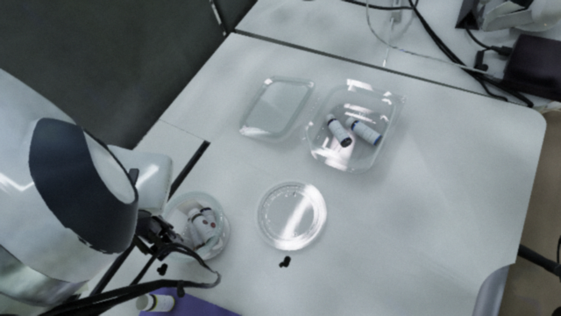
Q: Find the distance between the translucent rectangular plasticware located at (276, 103) and the yellow banded white vial located at (159, 305). Answer in m.
A: Straight line: 0.44 meters.
Q: For this image, determine the depth of the yellow banded white vial located at (159, 305). Answer in m.
A: About 0.44 meters from the camera.
Q: What is the distance between the camera and the dark rectangular box located at (539, 61)? Answer in m.
A: It's 0.55 meters away.
Q: How far are the dark rectangular box located at (539, 61) and the round plastic lid located at (296, 224) from each other? Answer in m.
A: About 0.58 meters, straight-line.
Q: How far away does the translucent rectangular plasticware located at (276, 103) sit from the point where this was shot? Answer in m.
A: Around 0.63 meters.
Q: Verify: point (484, 141) has smaller depth from the camera than point (421, 50). Yes or no?
A: yes
